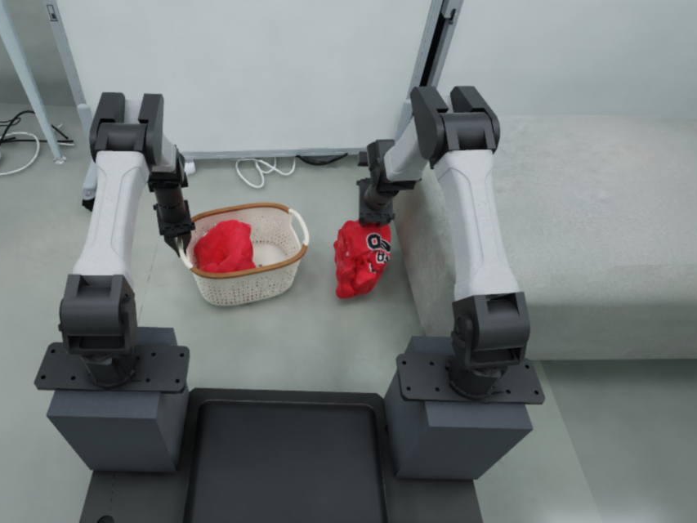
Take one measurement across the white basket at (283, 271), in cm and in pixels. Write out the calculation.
Physical size ≈ 30.0 cm
Edges: (185, 265), (308, 240)
Size in pixels = sqrt((308 - 185)^2 + (265 - 240)^2) = 126 px
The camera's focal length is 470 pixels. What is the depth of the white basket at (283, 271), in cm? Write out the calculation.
Depth = focal length * physical size / size in pixels = 470 * 30.0 / 126 = 111.9 cm
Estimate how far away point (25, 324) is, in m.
1.141
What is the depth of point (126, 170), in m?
0.652
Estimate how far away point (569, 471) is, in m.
0.972
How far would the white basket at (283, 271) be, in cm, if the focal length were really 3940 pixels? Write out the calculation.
Depth = focal length * physical size / size in pixels = 3940 * 30.0 / 126 = 938.1 cm
